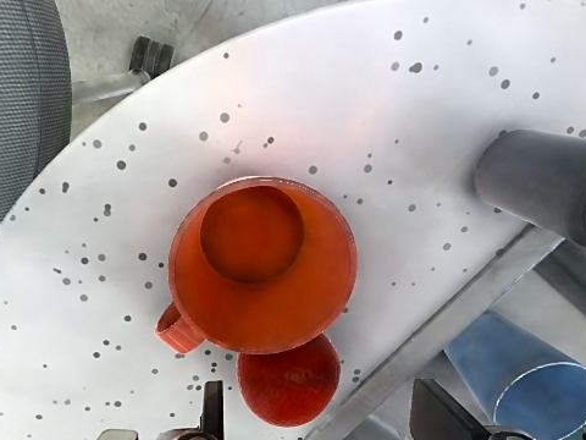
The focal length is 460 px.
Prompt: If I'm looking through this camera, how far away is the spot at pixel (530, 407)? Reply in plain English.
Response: The camera depth at the spot at pixel (530, 407) is 25.7 centimetres.

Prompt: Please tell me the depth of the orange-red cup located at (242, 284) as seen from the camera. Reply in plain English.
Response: From the viewpoint of this photo, the orange-red cup located at (242, 284) is 18.2 centimetres away.

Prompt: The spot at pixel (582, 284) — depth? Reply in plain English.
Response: From the viewpoint of this photo, the spot at pixel (582, 284) is 29.1 centimetres away.

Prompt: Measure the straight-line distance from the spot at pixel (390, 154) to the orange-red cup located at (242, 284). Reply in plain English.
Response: As the crow flies, the spot at pixel (390, 154) to the orange-red cup located at (242, 284) is 7.2 centimetres.

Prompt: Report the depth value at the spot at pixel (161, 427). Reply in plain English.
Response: Looking through the camera, the spot at pixel (161, 427) is about 19.8 centimetres away.

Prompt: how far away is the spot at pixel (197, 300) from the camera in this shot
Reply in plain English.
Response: The spot at pixel (197, 300) appears at a camera distance of 15.1 centimetres.

